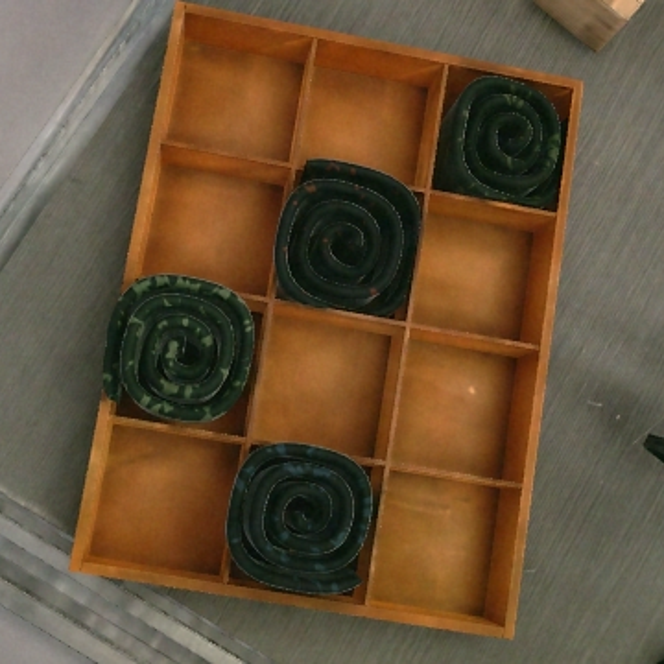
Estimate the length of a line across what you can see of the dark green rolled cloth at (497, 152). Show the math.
Physical span ≈ 7.9 cm
Endpoints: (489, 200), (512, 79)
Apparent span = √((512 - 489)² + (200 - 79)²) = 123 px
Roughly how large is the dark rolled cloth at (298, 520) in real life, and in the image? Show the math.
Physical span ≈ 8.2 cm
Endpoints: (289, 590), (308, 444)
Apparent span = √((308 - 289)² + (590 - 444)²) = 147 px
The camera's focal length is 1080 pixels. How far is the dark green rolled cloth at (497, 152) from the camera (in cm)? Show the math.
Depth = focal length × physical span / apparent span = 1080 × 7.9 / 123 = 69.4 cm
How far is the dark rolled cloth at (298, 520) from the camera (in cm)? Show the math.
Depth = focal length × physical span / apparent span = 1080 × 8.2 / 147 = 60.2 cm
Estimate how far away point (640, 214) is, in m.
0.727
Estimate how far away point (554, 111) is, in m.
0.676
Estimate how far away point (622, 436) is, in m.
0.705
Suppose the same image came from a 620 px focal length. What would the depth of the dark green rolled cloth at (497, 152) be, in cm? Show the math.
Depth = focal length × physical span / apparent span = 620 × 7.9 / 123 = 39.8 cm
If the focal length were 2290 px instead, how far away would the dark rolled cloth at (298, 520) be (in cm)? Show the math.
Depth = focal length × physical span / apparent span = 2290 × 8.2 / 147 = 127.7 cm
